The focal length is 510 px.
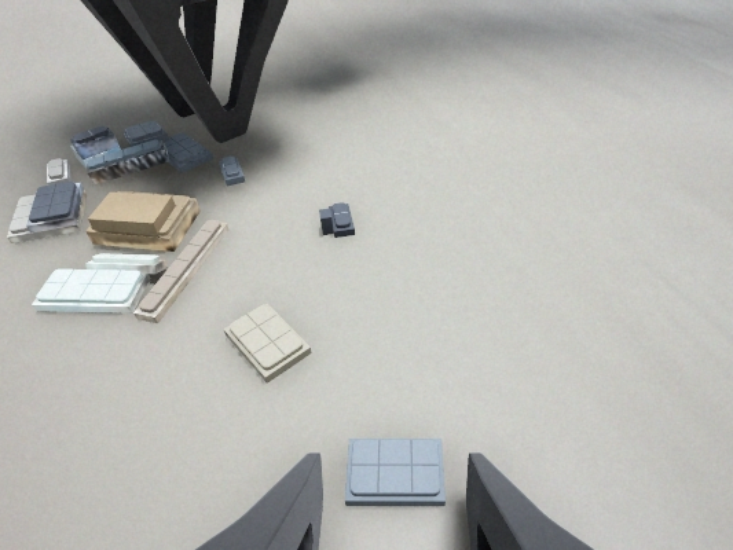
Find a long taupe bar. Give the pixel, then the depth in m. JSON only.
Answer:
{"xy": [179, 277], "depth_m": 0.175}

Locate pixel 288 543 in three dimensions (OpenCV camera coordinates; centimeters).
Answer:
(-1.3, 4.3, 8.3)

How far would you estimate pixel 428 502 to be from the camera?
0.120m

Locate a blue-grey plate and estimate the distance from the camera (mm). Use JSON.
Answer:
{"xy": [367, 472], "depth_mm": 124}

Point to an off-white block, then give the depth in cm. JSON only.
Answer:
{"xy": [17, 224], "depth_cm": 19.7}

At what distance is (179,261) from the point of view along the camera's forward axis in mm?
180

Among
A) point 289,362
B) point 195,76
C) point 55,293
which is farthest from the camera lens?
point 195,76

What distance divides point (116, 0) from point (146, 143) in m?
0.064

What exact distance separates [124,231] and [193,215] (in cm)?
2.5

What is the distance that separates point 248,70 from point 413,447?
6.44 inches

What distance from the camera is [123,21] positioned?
0.688 feet

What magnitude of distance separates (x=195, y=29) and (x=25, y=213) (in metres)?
0.105

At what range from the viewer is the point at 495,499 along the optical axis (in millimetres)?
86

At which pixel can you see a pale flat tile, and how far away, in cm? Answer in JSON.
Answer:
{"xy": [58, 292], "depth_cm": 17.1}

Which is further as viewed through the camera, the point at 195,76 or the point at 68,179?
the point at 68,179

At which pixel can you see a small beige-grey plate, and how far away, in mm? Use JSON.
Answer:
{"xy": [274, 359], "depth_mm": 149}

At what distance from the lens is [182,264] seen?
0.586 feet

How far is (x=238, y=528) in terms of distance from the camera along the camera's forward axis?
0.255 feet

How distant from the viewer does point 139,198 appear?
0.192 metres

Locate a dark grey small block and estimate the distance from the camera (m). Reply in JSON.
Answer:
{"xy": [334, 215], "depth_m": 0.194}

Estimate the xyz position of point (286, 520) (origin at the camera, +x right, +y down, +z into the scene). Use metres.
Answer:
(-0.013, 0.039, 0.082)

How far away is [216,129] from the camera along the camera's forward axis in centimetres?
22.1

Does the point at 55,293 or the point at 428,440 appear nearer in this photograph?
the point at 428,440
